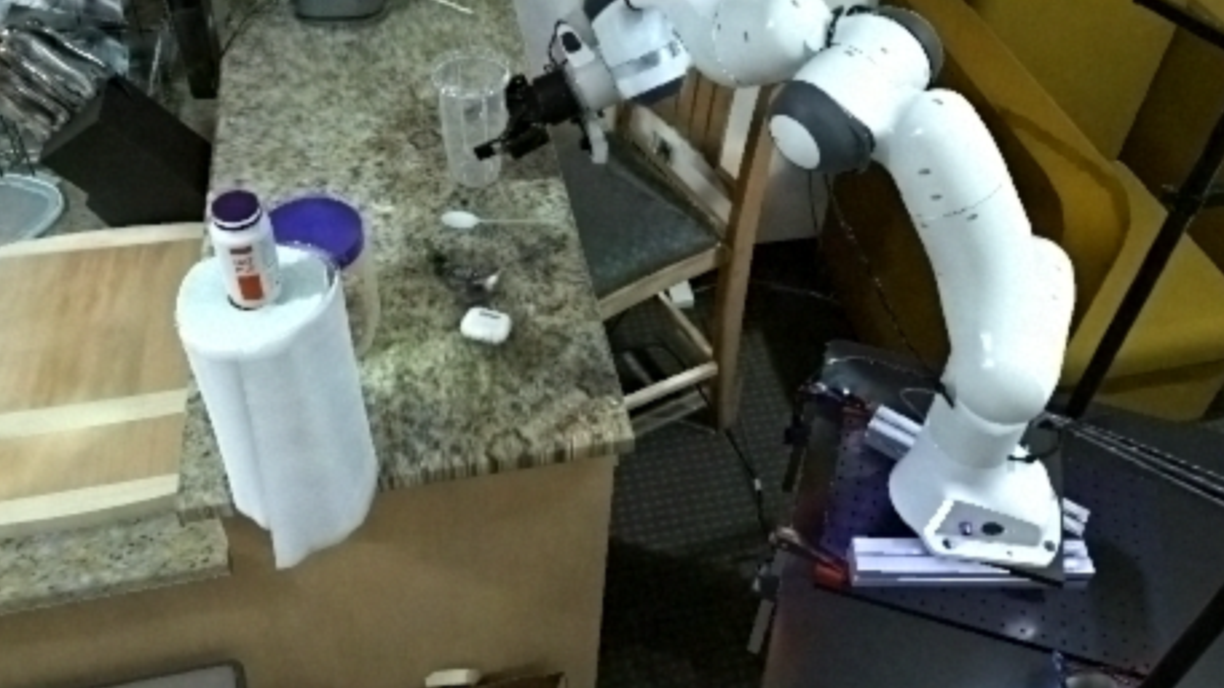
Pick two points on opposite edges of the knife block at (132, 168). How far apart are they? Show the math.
Real size ≈ 17.8 cm
Opposite edges: (96, 216), (173, 116)
Apparent size = sqrt((173 - 96)^2 + (216 - 116)^2) = 126 px
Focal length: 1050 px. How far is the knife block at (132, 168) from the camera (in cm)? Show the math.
Depth = focal length * real size / apparent size = 1050 * 17.8 / 126 = 148.3 cm
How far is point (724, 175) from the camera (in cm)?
201.4
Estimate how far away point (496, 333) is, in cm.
129.6
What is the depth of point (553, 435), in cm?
121.4
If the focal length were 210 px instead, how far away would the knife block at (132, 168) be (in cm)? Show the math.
Depth = focal length * real size / apparent size = 210 * 17.8 / 126 = 29.7 cm
